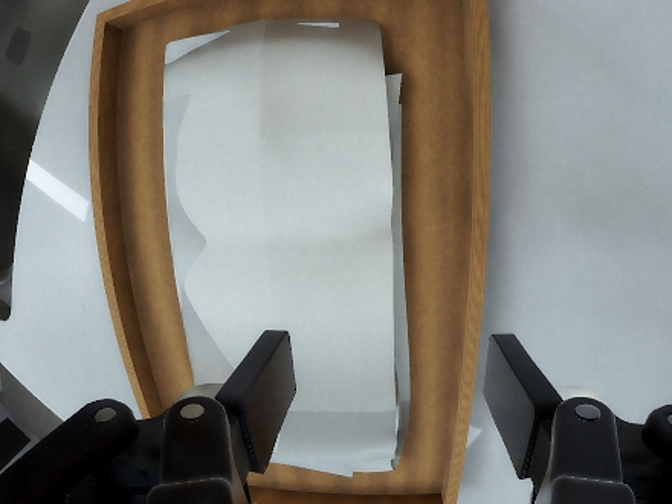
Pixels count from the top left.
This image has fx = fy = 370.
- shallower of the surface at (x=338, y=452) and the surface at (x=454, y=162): the surface at (x=454, y=162)
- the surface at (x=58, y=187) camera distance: 21.2 cm
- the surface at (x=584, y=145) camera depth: 16.3 cm
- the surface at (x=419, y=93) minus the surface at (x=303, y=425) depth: -3.0 cm
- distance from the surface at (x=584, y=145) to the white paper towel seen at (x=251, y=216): 17.7 cm
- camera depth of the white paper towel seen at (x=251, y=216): 17.5 cm
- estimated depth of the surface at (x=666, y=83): 14.4 cm
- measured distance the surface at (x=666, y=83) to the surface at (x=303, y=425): 30.0 cm
